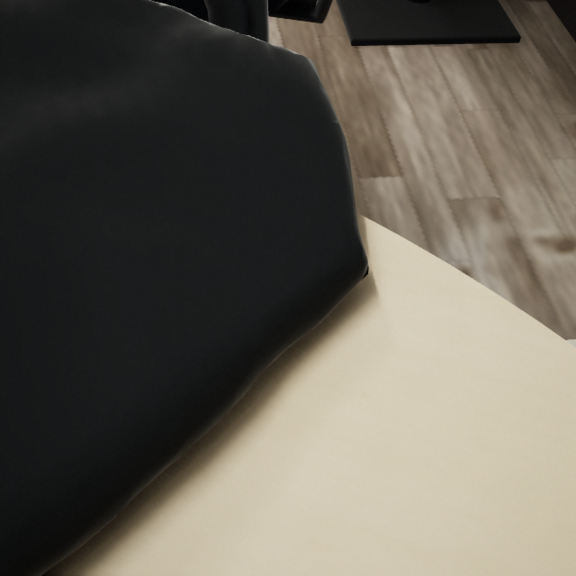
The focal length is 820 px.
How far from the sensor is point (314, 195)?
0.285m

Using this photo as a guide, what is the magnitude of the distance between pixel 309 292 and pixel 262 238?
26 millimetres

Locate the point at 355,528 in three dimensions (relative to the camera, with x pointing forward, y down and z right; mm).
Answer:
(228, 67, 19)

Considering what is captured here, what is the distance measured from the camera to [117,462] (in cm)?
20.9

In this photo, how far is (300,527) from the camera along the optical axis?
227 mm

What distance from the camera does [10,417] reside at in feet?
0.694

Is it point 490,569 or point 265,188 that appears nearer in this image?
point 490,569

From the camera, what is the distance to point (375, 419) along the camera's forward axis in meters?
0.253

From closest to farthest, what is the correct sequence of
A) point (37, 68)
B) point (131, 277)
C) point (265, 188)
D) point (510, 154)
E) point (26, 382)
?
point (26, 382)
point (131, 277)
point (265, 188)
point (37, 68)
point (510, 154)

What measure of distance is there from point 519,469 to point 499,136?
1.486 m

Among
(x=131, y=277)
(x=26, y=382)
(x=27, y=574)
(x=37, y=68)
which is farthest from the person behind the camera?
(x=37, y=68)

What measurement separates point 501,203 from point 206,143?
4.166 ft

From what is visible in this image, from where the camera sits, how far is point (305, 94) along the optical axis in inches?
12.61

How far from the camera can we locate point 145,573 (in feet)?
0.707

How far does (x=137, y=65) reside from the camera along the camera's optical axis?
13.32 inches

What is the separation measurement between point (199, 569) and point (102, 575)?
0.083ft

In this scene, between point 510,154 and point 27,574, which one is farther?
point 510,154

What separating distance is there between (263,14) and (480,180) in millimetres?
745

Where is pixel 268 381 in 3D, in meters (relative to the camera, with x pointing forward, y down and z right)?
(0.261, 0.030, -0.006)

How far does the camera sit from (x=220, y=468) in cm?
23.9

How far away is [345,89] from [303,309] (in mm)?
1537

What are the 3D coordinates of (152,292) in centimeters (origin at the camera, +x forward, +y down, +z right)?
(24.5, 0.1, -4.0)

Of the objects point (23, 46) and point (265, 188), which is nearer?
point (265, 188)
